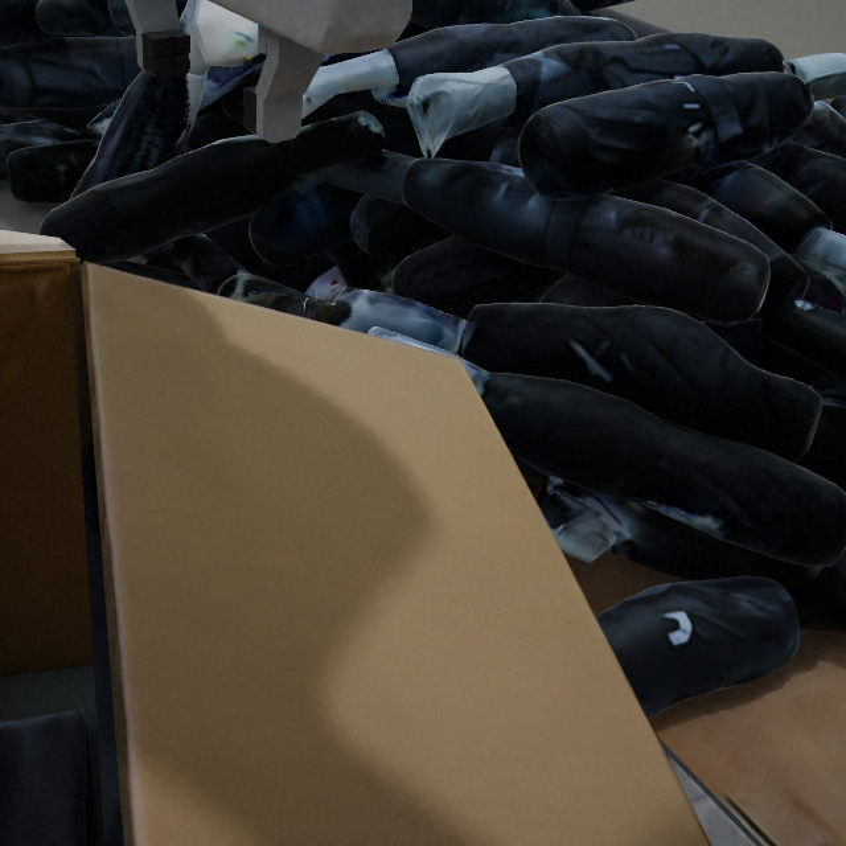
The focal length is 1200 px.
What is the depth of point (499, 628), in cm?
42.1
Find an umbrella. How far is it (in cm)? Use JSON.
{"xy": [584, 435], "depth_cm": 66.3}
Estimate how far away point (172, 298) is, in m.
0.510
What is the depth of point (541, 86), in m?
0.758
